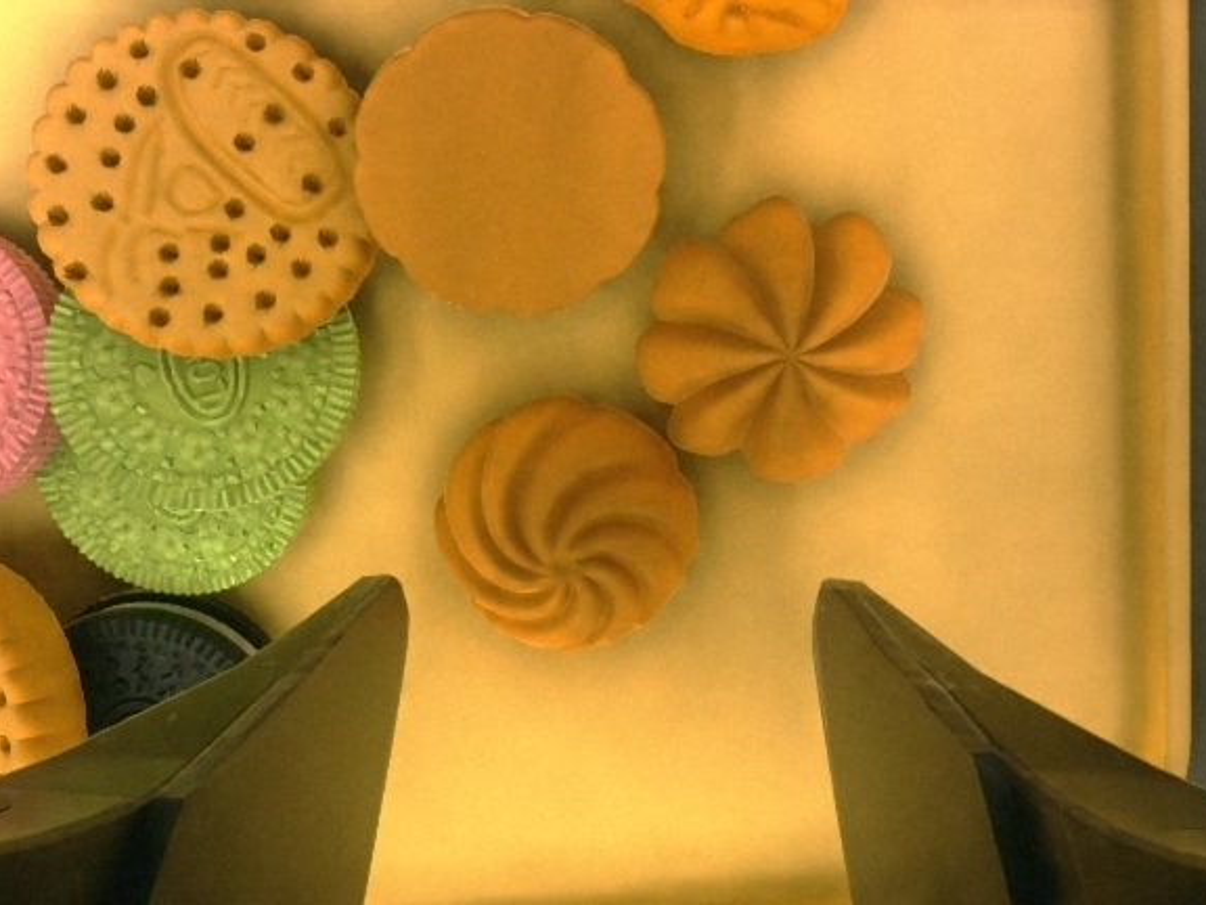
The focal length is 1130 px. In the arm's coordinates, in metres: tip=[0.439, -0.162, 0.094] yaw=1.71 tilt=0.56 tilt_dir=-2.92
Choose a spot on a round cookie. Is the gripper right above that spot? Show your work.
Round cookie: at (547, 170)
Spot straight below the gripper: (617, 505)
Error right in the image ≈ -0.009 m
Error up in the image ≈ 0.050 m
Image right, in the arm's axes = (cos(yaw), sin(yaw)) = (cos(1.71), sin(1.71)) = (-0.139, 0.990)
Image up, in the arm's axes = (-sin(yaw), cos(yaw)) = (-0.990, -0.139)
Move = error right × image right + error up × image up = -0.009 × (-0.139, 0.990) + 0.050 × (-0.990, -0.139) = (-0.048, -0.016) m
Goal = tip + move = (0.439, -0.162) + (-0.048, -0.016) = (0.391, -0.178) m
Length of the move = √((-0.048)² + (-0.016)²) = 0.051 m
Lined up (within 0.02 m)? 0.051 ≥ 0.02, so no
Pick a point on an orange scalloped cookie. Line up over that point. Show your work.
Orange scalloped cookie: at (534, 505)
Spot straight below the gripper: (617, 505)
Error right in the image ≈ -0.012 m
Error up in the image ≈ 0.000 m
Image right, in the arm's axes = (cos(yaw), sin(yaw)) = (cos(1.71), sin(1.71)) = (-0.139, 0.990)
Image up, in the arm's axes = (-sin(yaw), cos(yaw)) = (-0.990, -0.139)
Move = error right × image right + error up × image up = -0.012 × (-0.139, 0.990) + 0.000 × (-0.990, -0.139) = (0.002, -0.012) m
Goal = tip + move = (0.439, -0.162) + (0.002, -0.012) = (0.441, -0.174) m
Length of the move = √(0.002² + (-0.012)²) = 0.012 m
Already lined up (within 0.02 m)? 0.012 < 0.02, so yes
